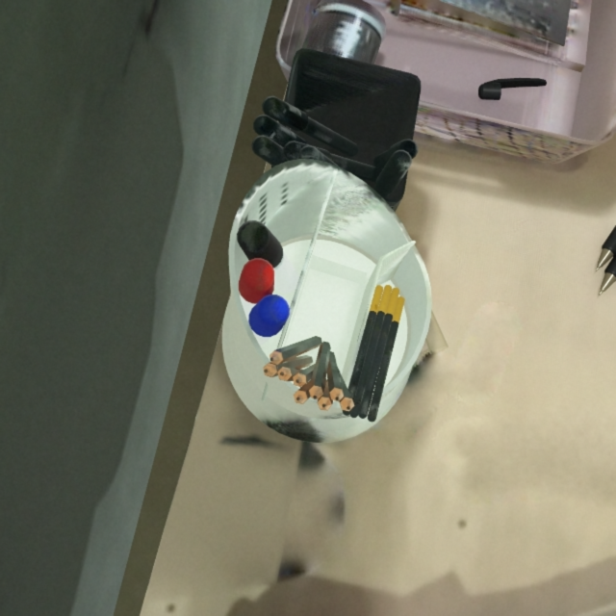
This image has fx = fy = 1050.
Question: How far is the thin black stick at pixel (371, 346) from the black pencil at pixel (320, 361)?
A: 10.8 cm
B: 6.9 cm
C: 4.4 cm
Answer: C

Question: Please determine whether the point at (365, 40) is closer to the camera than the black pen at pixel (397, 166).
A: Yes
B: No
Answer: B

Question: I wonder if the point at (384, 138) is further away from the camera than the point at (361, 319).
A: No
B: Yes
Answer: B

